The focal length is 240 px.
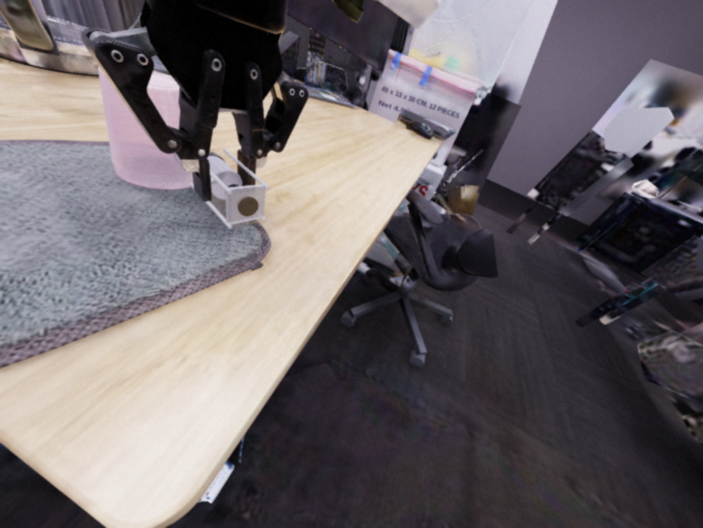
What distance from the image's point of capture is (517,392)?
1.105 metres

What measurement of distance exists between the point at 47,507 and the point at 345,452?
2.224ft

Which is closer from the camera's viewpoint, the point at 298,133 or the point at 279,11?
the point at 279,11

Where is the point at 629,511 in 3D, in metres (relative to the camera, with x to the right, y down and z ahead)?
(1.018, 0.904, 0.877)

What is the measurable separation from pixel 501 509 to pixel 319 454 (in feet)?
2.004

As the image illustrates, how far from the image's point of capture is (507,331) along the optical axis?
139.7 centimetres

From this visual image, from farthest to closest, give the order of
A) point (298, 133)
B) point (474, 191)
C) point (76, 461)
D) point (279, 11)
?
1. point (474, 191)
2. point (298, 133)
3. point (279, 11)
4. point (76, 461)

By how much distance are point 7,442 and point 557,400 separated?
1.644 meters

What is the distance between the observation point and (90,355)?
0.124m

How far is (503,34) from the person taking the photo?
2.989ft

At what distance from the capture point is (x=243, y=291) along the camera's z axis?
180 millimetres

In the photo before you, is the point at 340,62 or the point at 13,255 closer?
the point at 13,255

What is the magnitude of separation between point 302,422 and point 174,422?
78.2 centimetres

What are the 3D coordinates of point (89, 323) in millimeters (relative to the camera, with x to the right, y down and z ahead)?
(-144, 32, 131)

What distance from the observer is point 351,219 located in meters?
0.305

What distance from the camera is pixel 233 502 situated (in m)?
0.599

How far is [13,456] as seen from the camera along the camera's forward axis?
54.7 cm
